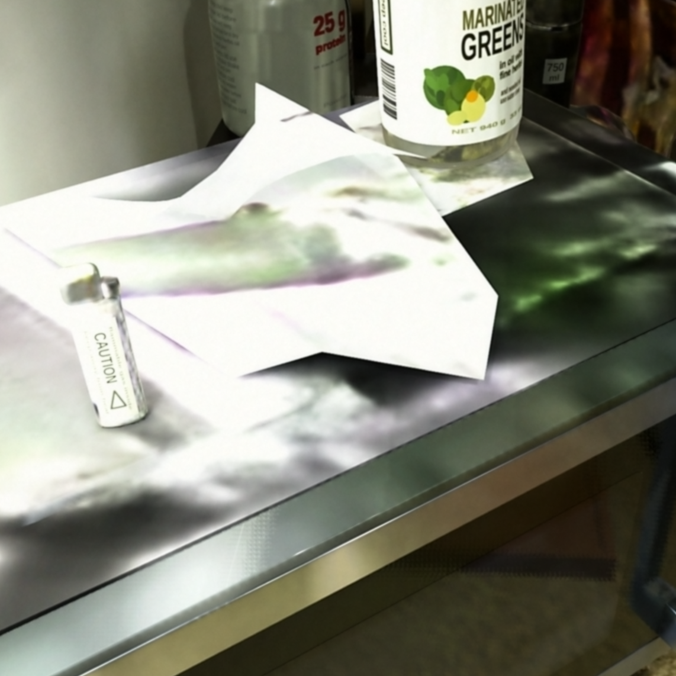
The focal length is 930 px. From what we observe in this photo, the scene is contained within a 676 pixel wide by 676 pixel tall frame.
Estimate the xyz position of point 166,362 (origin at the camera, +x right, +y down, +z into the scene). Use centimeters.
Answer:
(-8.4, 1.2, 46.1)

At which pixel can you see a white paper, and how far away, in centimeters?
(329, 240), 54.1 centimeters

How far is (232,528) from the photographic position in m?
0.378

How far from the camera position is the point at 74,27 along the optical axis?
3.386ft

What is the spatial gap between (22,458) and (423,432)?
17.7 centimetres

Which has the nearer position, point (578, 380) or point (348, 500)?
point (348, 500)

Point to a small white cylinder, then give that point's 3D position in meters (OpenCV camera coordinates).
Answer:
(105,357), at (-0.099, 0.008, 0.398)

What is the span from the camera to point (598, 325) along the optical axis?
472 millimetres

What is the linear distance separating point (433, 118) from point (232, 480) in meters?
0.283

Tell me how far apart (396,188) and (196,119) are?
3.291 ft

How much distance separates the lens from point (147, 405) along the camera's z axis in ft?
1.428

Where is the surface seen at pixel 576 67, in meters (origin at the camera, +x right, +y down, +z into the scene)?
(0.514, -0.583, 2.003)

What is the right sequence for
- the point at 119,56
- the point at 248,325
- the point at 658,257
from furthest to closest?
the point at 119,56 → the point at 658,257 → the point at 248,325

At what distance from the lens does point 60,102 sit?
1.006 m

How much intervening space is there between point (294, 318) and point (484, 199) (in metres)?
0.167

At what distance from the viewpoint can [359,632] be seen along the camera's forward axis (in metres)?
0.417

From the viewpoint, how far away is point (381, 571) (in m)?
0.402

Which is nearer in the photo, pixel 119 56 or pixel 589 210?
pixel 589 210

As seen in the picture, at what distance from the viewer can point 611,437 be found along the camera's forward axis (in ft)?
1.457
